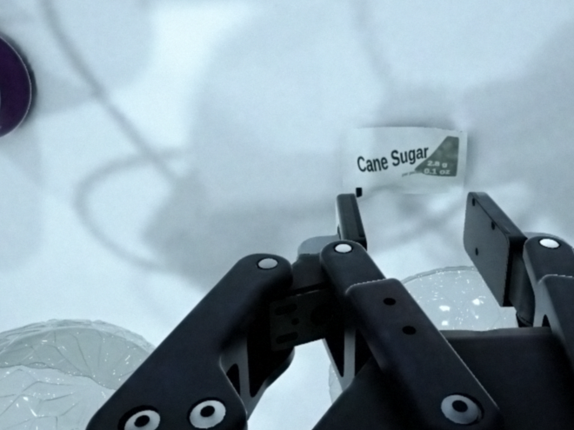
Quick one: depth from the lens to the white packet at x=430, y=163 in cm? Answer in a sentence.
Its depth is about 20.7 centimetres.
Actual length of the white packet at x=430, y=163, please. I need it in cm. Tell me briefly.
Looks like 5.3 centimetres.
